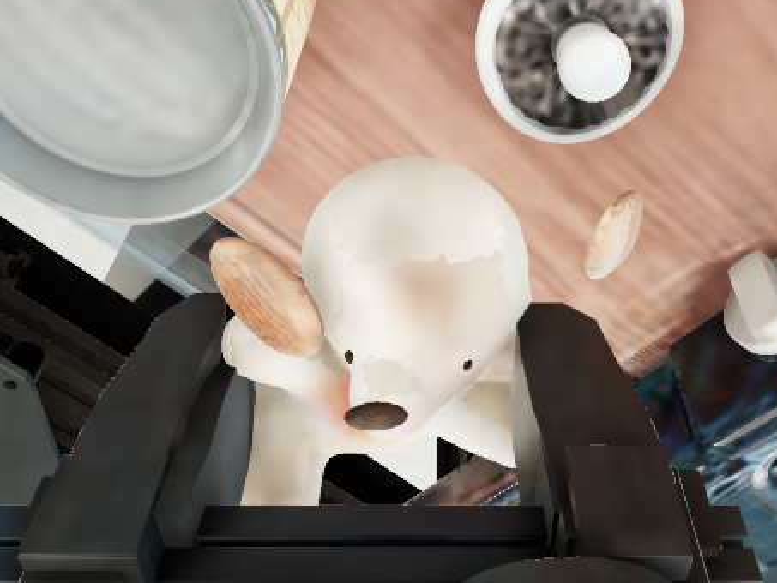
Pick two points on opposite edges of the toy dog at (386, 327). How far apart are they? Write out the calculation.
Real size ≈ 4.7 cm
Edge pixels: (221, 348), (524, 310)
Size in pixels = √((524 - 221)² + (348 - 310)²) = 305 px
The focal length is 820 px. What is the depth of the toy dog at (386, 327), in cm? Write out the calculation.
Distance = focal length × real size / size in pixels = 820 × 4.7 / 305 = 12.6 cm
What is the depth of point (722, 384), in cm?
23.6
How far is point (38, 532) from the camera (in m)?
0.098
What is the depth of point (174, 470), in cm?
10.8
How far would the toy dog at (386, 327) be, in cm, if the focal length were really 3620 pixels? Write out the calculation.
Distance = focal length × real size / size in pixels = 3620 × 4.7 / 305 = 55.8 cm
